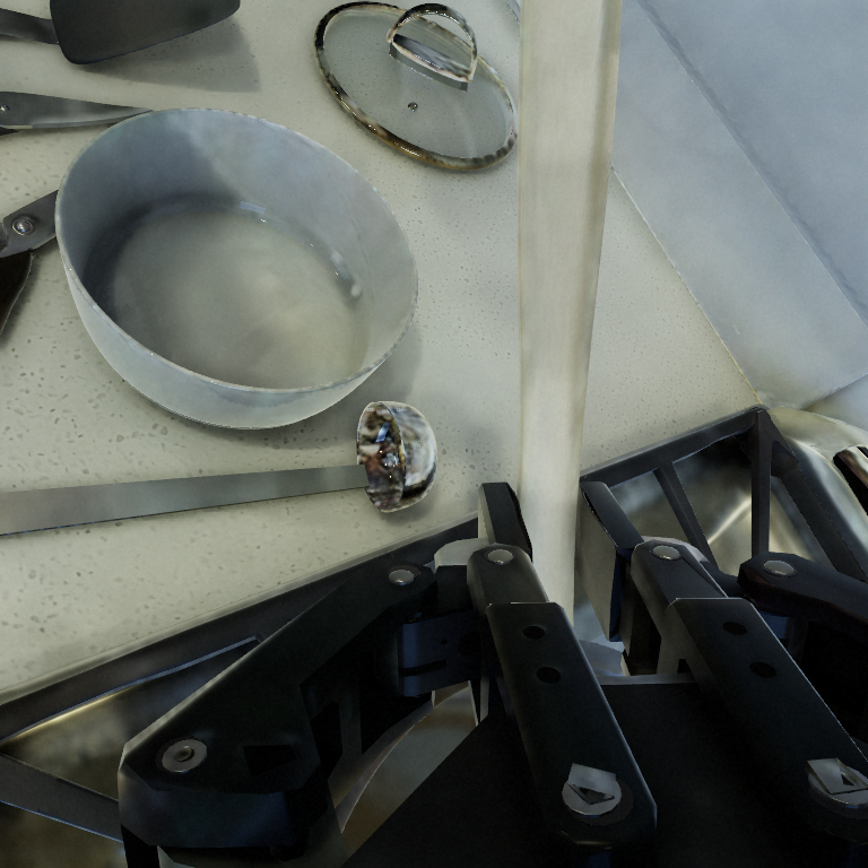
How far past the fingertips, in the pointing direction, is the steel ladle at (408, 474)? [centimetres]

16 centimetres.

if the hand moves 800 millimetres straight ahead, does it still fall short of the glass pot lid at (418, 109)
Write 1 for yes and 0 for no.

0

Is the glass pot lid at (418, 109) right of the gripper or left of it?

Left.

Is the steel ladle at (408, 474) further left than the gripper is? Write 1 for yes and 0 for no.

1

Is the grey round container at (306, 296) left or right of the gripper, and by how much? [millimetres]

Left: 97 millimetres.

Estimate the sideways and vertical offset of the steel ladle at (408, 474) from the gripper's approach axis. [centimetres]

Left: 3 centimetres, down: 5 centimetres.

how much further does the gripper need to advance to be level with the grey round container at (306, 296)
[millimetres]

266 millimetres.

